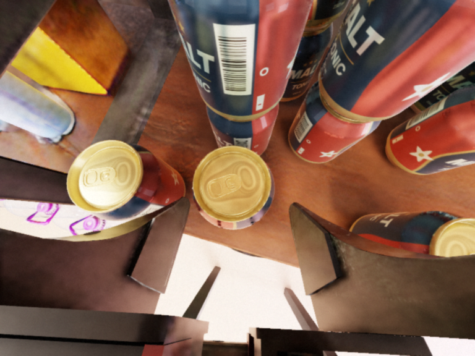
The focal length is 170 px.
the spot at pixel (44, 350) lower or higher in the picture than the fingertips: Lower
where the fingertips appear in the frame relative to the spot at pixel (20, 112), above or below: Below
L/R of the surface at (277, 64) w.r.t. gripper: Right
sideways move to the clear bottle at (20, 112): Left 9.9 inches
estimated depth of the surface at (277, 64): 3.2 inches
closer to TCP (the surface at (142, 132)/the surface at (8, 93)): The surface at (142, 132)
